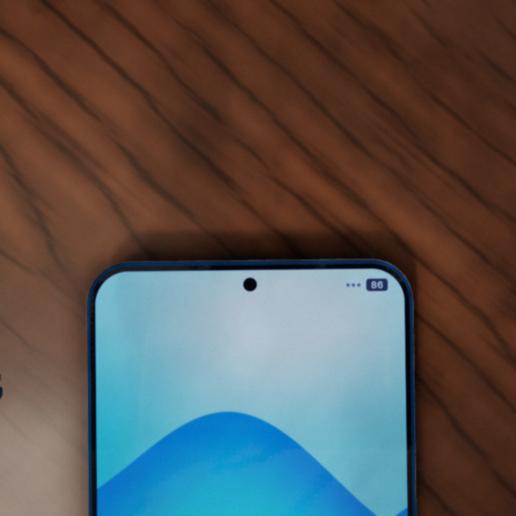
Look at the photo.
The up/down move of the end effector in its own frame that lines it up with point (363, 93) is 0.045 meters up.
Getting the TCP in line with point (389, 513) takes 0.025 meters to the right and 0.048 meters down.
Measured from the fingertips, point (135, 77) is 0.091 meters away.
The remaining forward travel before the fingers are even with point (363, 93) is 0.068 meters.
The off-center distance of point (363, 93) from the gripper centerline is 0.021 meters to the right.
